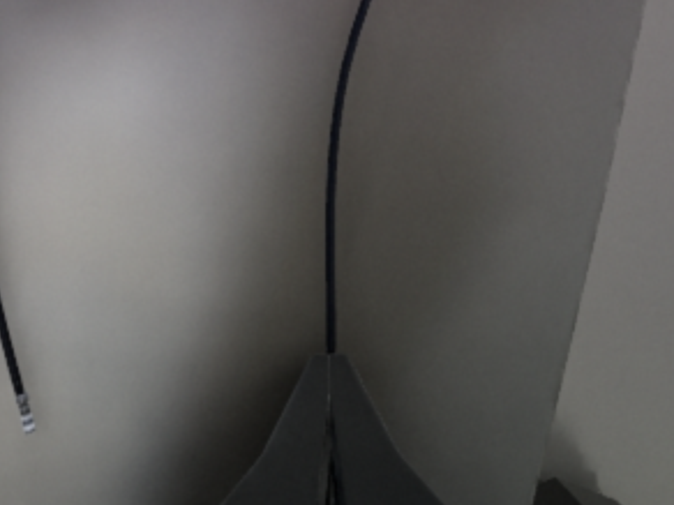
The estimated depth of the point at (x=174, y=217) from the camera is 4.4 inches.
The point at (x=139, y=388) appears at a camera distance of 4.5 inches.
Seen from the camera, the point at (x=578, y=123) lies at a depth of 4.4 inches.
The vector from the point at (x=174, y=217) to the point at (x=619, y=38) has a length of 3.6 inches.
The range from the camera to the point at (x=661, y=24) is 33.4 inches.
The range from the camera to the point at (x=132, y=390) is 4.5 inches.
